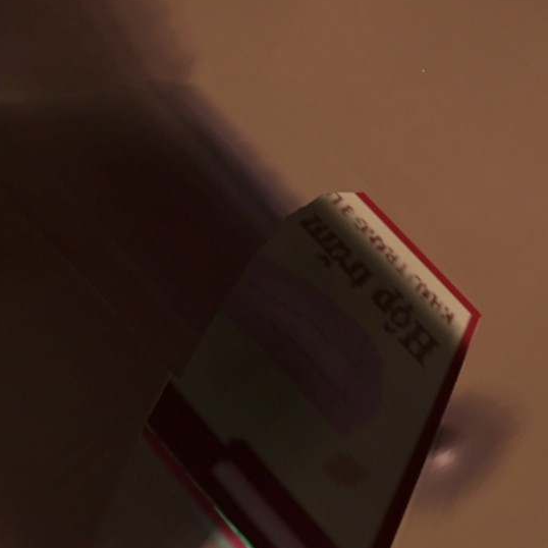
Question: Find the depth of the box at <328, 358>. Give it in millimeters.
Answer: 209

Question: How far away from the viewer does the surface at <528, 320> sit, in millimeters?
Answer: 252

Question: is the surface at <308, 220> further away than 100 mm from cam
Yes or no?
Answer: yes

Question: How far does the surface at <397, 385> lie from the point of view of this shot, in millimeters?
Answer: 222

